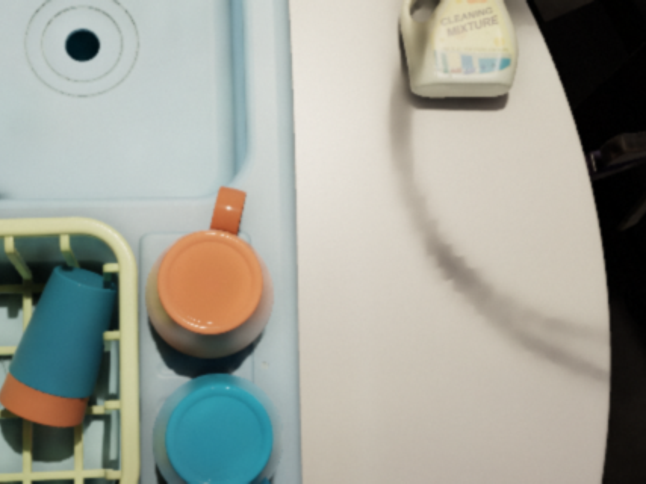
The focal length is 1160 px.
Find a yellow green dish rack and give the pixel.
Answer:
(27,229)

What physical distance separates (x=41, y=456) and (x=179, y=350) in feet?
0.346

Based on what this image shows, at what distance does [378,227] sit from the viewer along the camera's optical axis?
2.158ft

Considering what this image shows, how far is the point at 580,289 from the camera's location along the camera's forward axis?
663mm

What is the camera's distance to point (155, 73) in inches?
24.44

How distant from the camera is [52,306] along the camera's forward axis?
0.539 m

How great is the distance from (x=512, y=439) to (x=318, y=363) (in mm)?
116

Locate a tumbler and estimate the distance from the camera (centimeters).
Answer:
[50, 412], 54.2 centimeters

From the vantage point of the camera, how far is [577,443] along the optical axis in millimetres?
647

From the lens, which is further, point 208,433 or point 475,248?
point 475,248

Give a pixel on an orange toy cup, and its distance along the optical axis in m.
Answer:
(195, 292), 0.498 m

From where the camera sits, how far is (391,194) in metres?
0.662

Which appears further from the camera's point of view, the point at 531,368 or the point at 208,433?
the point at 531,368

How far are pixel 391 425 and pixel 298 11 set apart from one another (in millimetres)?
243

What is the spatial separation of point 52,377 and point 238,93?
0.556ft

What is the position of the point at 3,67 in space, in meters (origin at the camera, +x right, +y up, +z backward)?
(-0.168, 0.092, -0.613)

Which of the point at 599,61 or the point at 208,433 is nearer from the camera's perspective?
the point at 208,433

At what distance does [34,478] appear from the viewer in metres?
0.571

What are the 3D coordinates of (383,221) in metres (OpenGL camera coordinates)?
(0.034, 0.012, -0.659)

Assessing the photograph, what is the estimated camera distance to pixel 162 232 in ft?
1.786
